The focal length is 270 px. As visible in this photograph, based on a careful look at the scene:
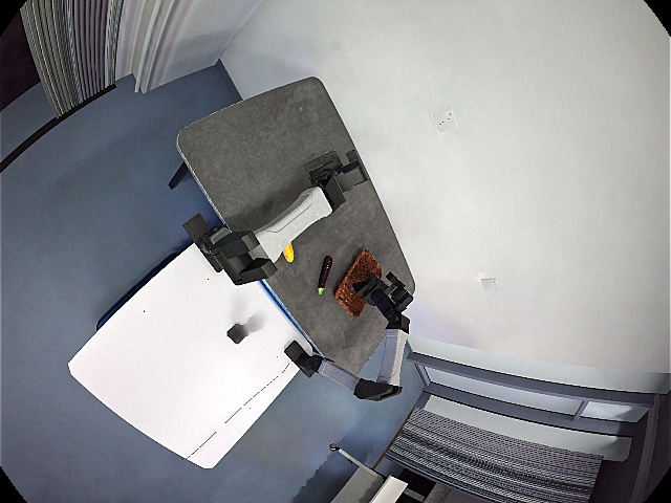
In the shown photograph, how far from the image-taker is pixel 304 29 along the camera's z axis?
3.221 ft

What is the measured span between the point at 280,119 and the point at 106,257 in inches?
45.83

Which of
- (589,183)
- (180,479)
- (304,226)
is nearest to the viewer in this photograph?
(304,226)

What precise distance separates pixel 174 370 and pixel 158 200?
1.013 meters

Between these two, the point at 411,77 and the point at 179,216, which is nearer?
the point at 411,77

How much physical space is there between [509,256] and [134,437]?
2394 millimetres

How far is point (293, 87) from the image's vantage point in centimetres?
103.9

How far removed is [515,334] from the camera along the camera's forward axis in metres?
1.384

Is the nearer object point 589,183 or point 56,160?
point 589,183

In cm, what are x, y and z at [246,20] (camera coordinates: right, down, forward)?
(-48.5, -126.7, 107.2)

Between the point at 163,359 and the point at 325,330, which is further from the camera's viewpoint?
the point at 325,330

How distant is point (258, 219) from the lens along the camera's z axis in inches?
38.17

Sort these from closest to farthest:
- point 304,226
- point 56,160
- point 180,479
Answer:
1. point 304,226
2. point 56,160
3. point 180,479

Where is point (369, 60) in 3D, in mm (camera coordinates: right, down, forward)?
(141, -793, 941)

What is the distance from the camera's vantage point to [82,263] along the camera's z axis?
3.343ft

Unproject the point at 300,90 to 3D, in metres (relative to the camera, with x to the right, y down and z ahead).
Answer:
(-0.156, -0.713, 1.066)

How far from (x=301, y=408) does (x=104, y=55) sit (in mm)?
2717

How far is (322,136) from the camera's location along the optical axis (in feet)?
3.803

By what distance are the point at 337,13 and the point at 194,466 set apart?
9.194 feet

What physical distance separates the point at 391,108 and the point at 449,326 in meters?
1.445

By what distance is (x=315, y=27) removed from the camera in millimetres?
949

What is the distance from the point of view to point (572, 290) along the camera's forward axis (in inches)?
37.87

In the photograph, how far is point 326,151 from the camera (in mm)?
1178
